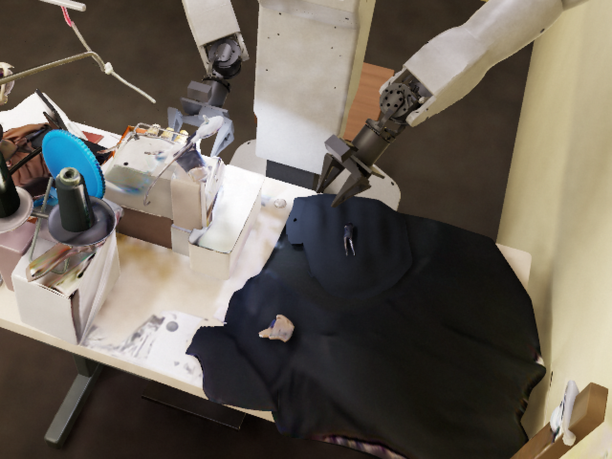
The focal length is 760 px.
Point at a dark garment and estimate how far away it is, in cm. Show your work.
Location: (394, 256)
Opposite edges: (288, 241), (410, 253)
Size in the image = √((410 − 288)² + (253 − 241)²) = 123 px
True size ≈ 23.4 cm
Depth = focal length × true size ÷ size in the image = 760 × 23.4 ÷ 123 = 144.6 cm
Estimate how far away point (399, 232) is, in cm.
147.4
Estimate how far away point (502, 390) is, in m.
1.27
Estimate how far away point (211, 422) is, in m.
1.94
